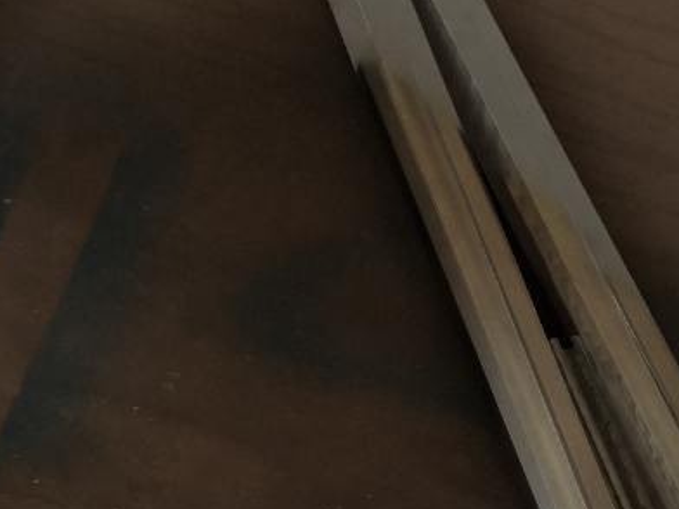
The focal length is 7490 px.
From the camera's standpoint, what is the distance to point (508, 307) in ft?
14.771

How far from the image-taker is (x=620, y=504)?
14.479 ft

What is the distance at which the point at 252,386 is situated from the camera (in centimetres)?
447.7

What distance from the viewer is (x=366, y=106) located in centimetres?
465.5

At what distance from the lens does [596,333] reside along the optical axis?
177.47 inches

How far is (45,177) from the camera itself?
179.62 inches
